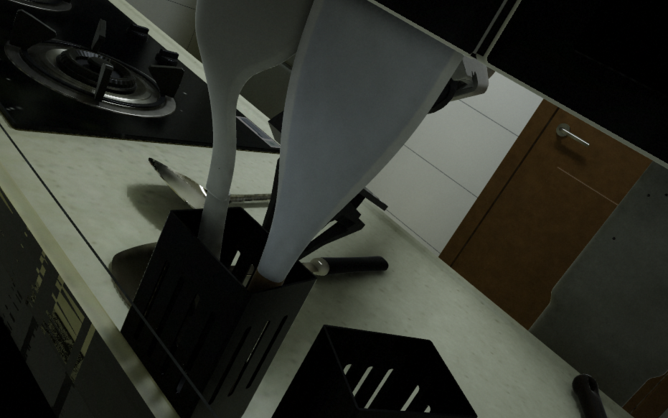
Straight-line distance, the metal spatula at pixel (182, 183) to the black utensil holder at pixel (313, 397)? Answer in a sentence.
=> As the crow flies, the metal spatula at pixel (182, 183) to the black utensil holder at pixel (313, 397) is 38.4 centimetres.
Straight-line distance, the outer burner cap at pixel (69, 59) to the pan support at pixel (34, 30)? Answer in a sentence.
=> As the crow flies, the outer burner cap at pixel (69, 59) to the pan support at pixel (34, 30) is 5.6 centimetres.
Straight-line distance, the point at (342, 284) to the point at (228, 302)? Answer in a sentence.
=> As the crow flies, the point at (342, 284) to the point at (228, 302) is 34.1 centimetres.
